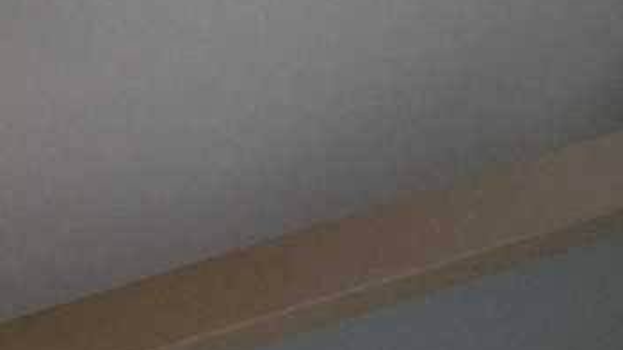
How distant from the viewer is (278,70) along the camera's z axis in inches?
15.90

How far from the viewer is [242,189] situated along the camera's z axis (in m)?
0.426

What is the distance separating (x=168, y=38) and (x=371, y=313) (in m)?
0.124

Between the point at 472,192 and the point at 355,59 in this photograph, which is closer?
the point at 355,59

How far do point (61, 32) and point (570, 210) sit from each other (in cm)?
11.1

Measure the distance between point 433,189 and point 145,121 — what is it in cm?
6.8

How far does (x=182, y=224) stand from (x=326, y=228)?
2.8 cm

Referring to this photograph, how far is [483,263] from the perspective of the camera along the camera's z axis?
0.451 m

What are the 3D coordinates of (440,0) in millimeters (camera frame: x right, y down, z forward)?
(18, -24, 409)

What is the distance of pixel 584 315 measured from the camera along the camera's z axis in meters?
0.540

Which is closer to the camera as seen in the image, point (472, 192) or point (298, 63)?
point (298, 63)

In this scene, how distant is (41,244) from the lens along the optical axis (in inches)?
16.24

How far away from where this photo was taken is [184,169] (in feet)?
1.357

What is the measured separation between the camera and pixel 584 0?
0.427 m

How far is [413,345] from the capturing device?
51.7 cm

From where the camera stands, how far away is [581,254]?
0.517 meters

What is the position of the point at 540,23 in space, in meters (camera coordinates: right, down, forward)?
(0.033, -0.022, 0.427)

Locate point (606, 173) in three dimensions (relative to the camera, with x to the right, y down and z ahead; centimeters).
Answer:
(4.5, 0.0, 46.0)

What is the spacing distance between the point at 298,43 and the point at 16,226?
0.046 meters

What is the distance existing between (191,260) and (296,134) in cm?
2.9
